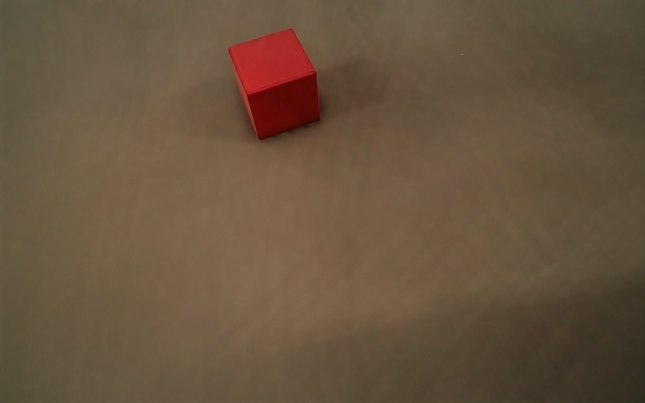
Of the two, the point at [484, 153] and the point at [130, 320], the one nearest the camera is the point at [130, 320].
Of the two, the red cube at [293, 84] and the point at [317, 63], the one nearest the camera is the red cube at [293, 84].
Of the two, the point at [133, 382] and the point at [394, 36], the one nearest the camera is the point at [133, 382].
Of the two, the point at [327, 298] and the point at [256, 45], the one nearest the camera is the point at [327, 298].
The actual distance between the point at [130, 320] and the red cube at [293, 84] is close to 181mm.
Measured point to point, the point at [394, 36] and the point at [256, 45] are 132mm apart.
